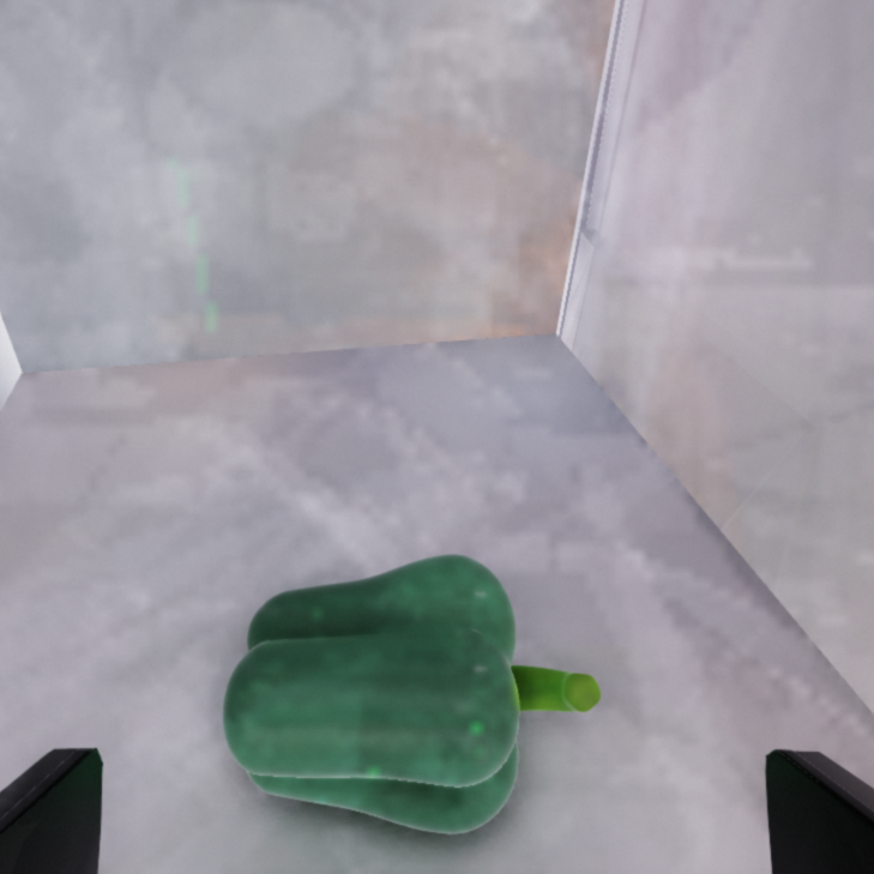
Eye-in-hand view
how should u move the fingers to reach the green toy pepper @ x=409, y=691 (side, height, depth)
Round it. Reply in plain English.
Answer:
In the end effector's own frame, reaching the green toy pepper @ x=409, y=691 takes a move of 0.00 m left, 0.01 m up and 0.01 m forward.
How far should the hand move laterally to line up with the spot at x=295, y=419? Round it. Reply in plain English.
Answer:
For the fingers to line up with the spot at x=295, y=419, the hand should shift 0.05 m left.
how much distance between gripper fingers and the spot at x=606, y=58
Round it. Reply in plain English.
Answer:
Straight-line range from the fingertips to the spot at x=606, y=58: 0.25 m.
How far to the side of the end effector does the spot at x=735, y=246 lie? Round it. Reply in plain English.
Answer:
The left/right gap between the gripper fingers and the spot at x=735, y=246 measures 0.09 m right.
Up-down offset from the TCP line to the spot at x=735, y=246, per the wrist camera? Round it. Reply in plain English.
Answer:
In the gripper's own frame, the spot at x=735, y=246's up/down displacement from the approach line is 0.11 m up.
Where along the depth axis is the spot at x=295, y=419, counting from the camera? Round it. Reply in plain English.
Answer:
Along the camera's viewing axis, the spot at x=295, y=419 is 0.25 m out.
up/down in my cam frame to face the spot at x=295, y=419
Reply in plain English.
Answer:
Pointing the TCP at the spot at x=295, y=419 means moving it in the image up.
